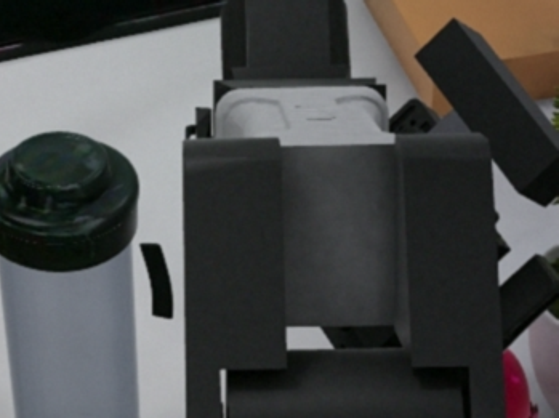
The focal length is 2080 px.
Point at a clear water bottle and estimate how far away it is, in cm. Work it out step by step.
Location: (61, 375)
Opposite edges: (11, 381), (137, 371)
Apparent span = sqrt((137 - 11)^2 + (381 - 371)^2) = 126 px
Physical span: about 6.6 cm
Depth = focal length * physical span / apparent span = 2080 * 6.6 / 126 = 109.0 cm
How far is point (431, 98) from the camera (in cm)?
136.9
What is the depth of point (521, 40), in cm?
137.2
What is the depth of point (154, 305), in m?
1.112
